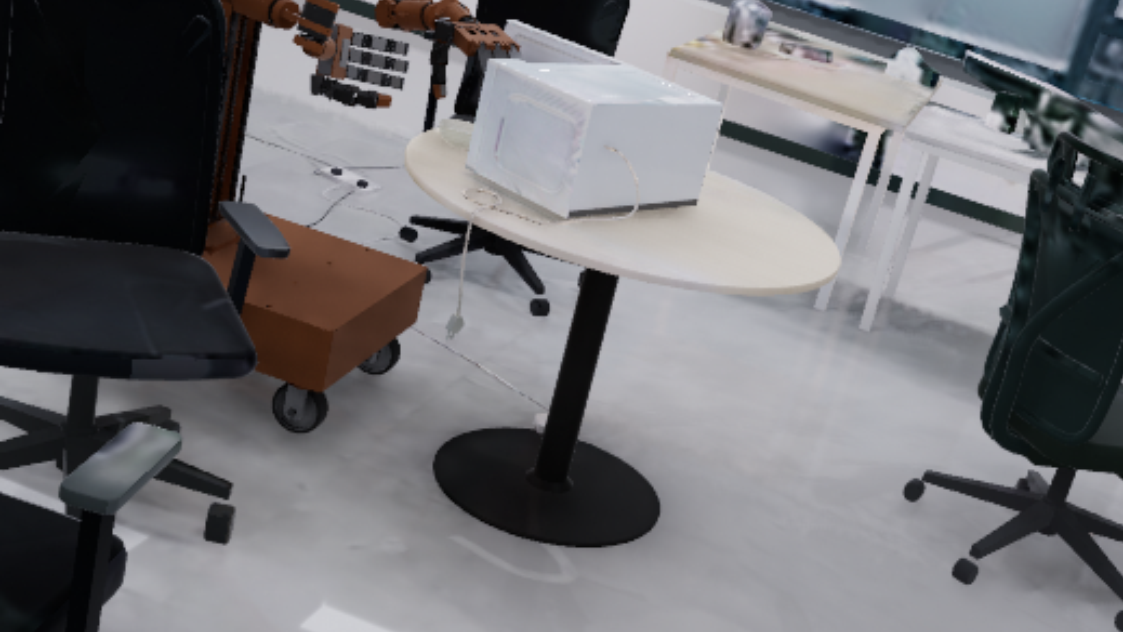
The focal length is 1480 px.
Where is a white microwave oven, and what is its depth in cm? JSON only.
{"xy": [524, 128], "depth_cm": 304.1}
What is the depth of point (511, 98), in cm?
304.9
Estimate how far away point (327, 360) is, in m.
3.331
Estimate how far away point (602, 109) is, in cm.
295.4
